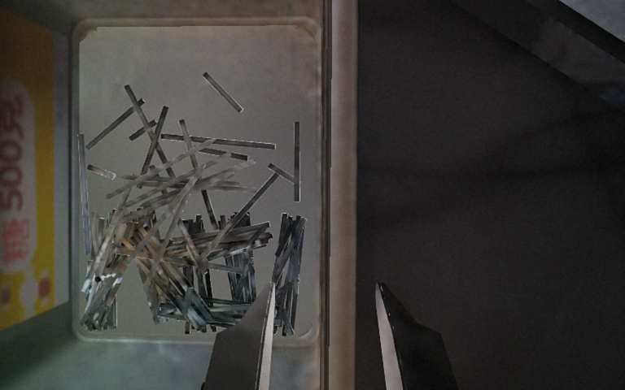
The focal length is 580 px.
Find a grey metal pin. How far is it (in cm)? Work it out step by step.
Location: (175, 180)
Opposite edges: (118, 209), (231, 153)
Apparent size = sqrt((231 - 118)^2 + (209 - 153)^2) = 126 px
Real size ≈ 6.2 cm
Distance from the camera = focal length * real size / apparent size = 580 * 6.2 / 126 = 28.5 cm
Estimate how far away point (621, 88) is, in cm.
22.2
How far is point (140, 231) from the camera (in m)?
0.285
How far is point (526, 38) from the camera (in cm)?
23.3
